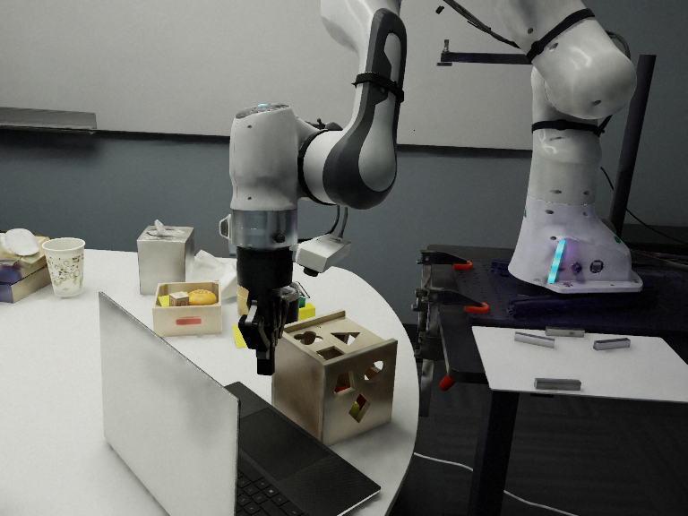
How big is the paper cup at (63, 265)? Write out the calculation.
Actual size ≈ 13.4 cm
Edges: (63, 238), (63, 296)
Size in pixels = 296 − 238 = 58 px
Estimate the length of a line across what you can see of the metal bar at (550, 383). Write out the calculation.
Actual size ≈ 6.0 cm
Edges: (534, 383), (580, 385)
Size in pixels = √((580 − 534)² + (385 − 383)²) = 46 px
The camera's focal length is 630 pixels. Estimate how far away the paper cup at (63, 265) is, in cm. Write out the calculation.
Depth = focal length × actual size / size in pixels = 630 × 13.4 / 58 = 145.6 cm
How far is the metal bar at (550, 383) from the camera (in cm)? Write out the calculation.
Depth = focal length × actual size / size in pixels = 630 × 6.0 / 46 = 82.2 cm
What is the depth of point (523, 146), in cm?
244.3
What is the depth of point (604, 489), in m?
1.92
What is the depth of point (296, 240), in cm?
82.2
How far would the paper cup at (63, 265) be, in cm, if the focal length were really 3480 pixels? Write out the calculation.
Depth = focal length × actual size / size in pixels = 3480 × 13.4 / 58 = 804.0 cm
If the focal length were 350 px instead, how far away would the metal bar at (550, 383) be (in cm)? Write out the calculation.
Depth = focal length × actual size / size in pixels = 350 × 6.0 / 46 = 45.7 cm
